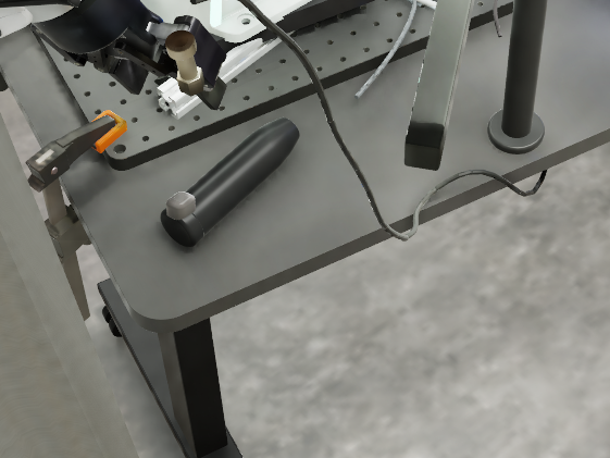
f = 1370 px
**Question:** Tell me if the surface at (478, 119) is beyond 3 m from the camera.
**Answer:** no

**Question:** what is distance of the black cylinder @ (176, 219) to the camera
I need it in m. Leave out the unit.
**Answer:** 1.15

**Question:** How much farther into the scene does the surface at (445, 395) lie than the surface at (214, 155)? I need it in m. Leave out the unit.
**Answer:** 0.83

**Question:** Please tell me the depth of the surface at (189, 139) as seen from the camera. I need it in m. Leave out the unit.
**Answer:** 1.24

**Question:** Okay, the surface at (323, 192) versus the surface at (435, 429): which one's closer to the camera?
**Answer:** surface at (323, 192)

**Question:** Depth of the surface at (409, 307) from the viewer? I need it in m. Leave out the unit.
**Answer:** 2.17

